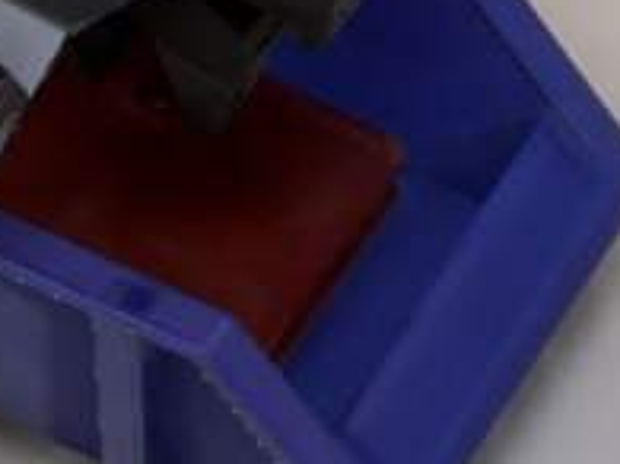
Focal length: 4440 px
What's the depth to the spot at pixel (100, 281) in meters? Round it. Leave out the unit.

0.89

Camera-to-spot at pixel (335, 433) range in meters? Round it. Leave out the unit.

0.91

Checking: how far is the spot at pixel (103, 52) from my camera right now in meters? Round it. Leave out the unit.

0.96

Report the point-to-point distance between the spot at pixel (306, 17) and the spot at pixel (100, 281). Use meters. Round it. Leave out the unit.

0.07

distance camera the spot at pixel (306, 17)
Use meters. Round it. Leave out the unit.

0.86

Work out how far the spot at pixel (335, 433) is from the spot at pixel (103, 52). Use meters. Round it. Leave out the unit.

0.11

